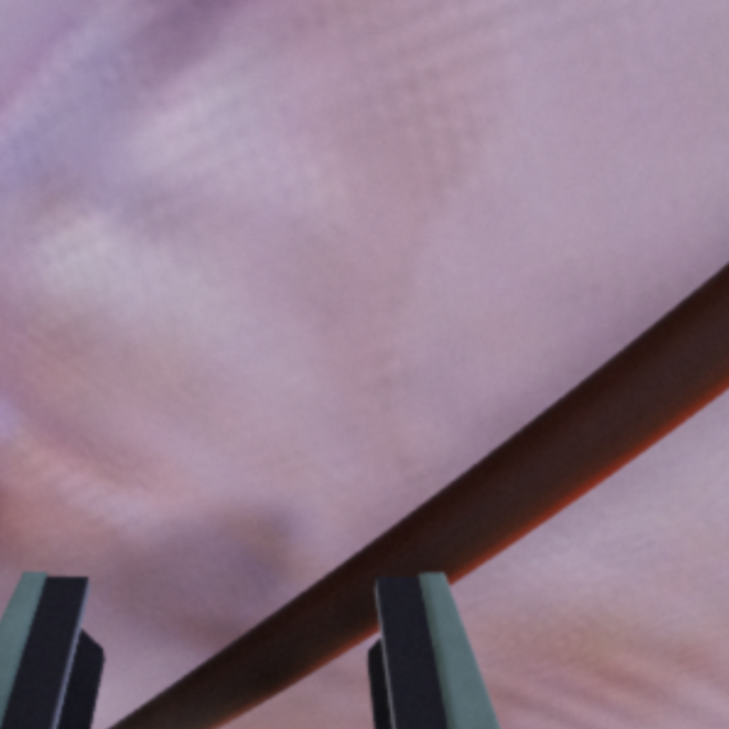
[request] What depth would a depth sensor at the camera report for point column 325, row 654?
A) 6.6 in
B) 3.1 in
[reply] A) 6.6 in
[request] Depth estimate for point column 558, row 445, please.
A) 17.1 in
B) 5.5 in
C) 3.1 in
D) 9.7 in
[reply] B) 5.5 in
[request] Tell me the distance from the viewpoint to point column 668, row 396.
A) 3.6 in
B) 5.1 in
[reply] B) 5.1 in
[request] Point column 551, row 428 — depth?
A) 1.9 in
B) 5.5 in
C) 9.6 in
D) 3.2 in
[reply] B) 5.5 in
